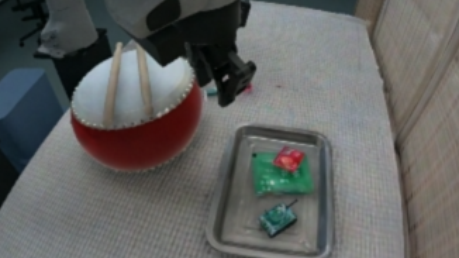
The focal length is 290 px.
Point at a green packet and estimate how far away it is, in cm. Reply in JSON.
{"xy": [269, 175], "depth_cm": 48.3}
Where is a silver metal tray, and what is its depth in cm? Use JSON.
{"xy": [228, 223], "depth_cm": 43.7}
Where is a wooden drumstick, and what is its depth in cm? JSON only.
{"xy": [117, 59], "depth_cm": 45.7}
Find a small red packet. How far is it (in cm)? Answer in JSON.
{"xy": [286, 155], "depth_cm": 49.7}
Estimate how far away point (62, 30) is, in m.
0.684
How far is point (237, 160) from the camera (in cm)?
51.1
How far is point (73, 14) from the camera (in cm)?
67.5
